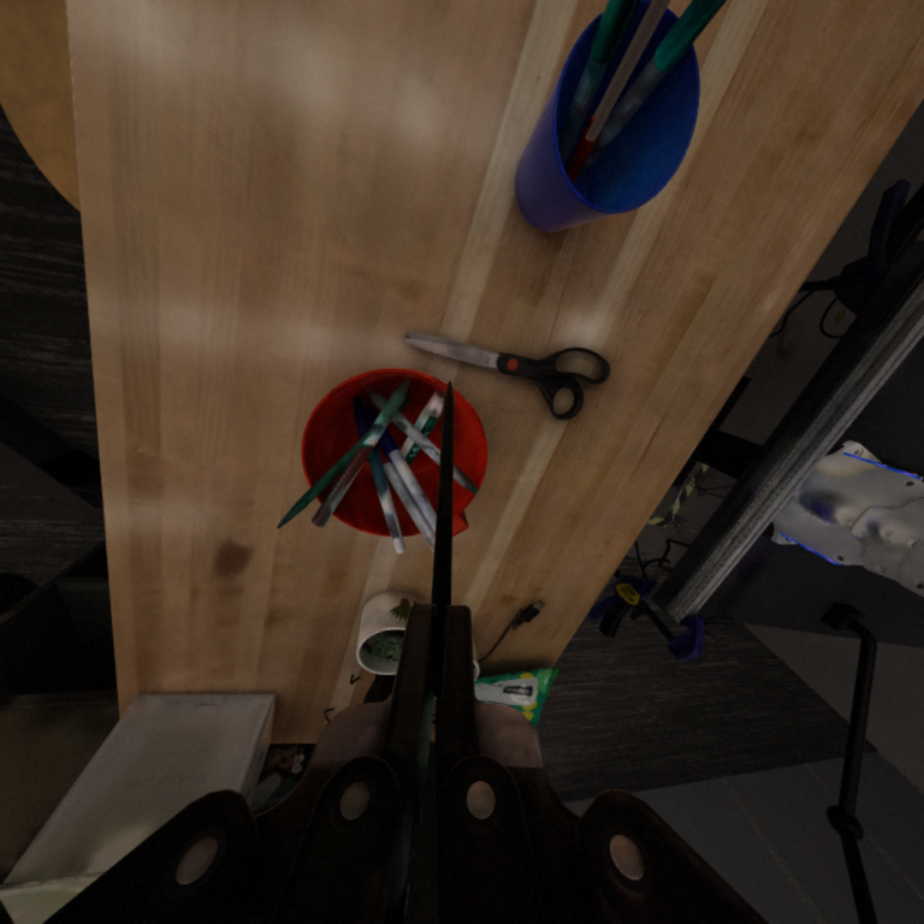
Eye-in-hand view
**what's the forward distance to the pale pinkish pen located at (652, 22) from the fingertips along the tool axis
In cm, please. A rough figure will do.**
12 centimetres.

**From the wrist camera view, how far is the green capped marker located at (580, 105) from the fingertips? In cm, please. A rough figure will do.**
Something like 28 centimetres.

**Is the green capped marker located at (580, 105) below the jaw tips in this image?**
No.

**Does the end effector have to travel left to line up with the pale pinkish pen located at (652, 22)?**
no

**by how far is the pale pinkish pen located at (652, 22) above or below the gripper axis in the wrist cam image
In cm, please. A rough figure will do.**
Estimate: 23 centimetres up.

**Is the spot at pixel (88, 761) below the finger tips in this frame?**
Yes.

